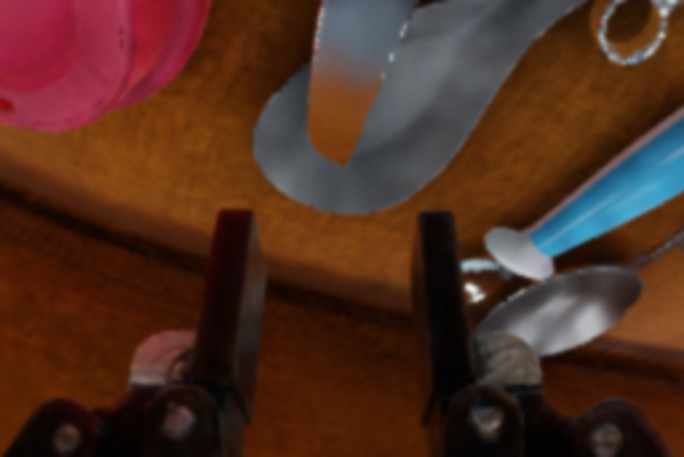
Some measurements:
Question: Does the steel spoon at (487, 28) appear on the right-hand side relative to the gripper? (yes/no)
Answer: Yes.

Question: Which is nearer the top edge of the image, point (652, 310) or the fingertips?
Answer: The fingertips.

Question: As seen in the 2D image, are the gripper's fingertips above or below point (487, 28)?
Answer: Below.

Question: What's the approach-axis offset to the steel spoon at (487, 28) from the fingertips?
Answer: 3.5 cm.

